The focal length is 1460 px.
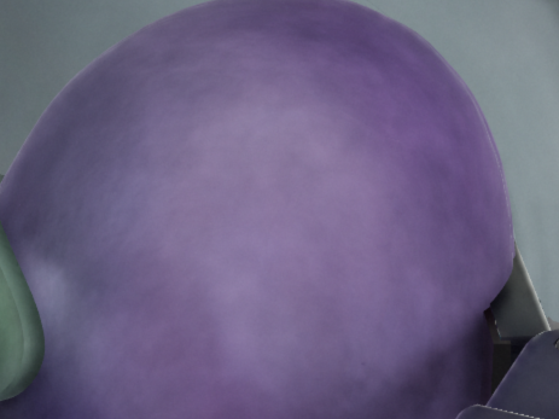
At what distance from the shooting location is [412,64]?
16.5 cm

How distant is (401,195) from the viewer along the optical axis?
15.3 cm

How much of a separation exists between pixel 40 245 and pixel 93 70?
22 mm

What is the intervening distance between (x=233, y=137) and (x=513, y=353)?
39mm

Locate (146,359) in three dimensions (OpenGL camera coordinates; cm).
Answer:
(-1.3, -1.5, -14.8)

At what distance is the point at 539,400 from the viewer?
14.1 centimetres

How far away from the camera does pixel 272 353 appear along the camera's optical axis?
5.77 inches

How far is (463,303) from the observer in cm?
16.1

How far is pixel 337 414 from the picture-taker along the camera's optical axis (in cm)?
15.0

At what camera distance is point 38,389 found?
157 millimetres

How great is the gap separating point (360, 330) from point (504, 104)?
0.158 m

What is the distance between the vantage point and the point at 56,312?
6.07 inches

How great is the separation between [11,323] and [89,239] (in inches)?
0.52

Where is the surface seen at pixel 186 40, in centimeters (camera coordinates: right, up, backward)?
(-1.0, 1.8, -15.9)

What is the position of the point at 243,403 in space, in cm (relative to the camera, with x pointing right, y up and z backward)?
(-0.4, -2.0, -14.7)

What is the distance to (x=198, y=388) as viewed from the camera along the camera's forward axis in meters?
0.147

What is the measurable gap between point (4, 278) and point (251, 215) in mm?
29
